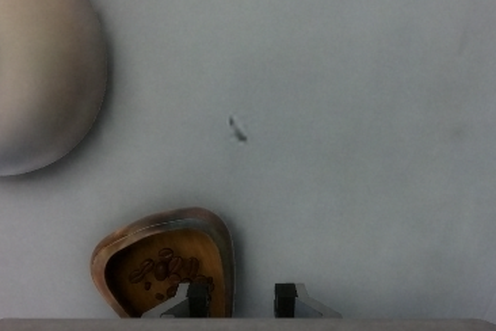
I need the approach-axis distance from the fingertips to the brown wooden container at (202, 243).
0.032 metres.
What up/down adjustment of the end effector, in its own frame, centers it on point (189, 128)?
Up 0.079 metres.
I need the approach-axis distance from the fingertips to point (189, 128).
0.038 metres.
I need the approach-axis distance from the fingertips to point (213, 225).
0.012 metres.
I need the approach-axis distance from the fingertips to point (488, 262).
0.057 metres.
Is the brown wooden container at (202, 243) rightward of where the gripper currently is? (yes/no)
No.
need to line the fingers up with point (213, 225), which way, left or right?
Left.
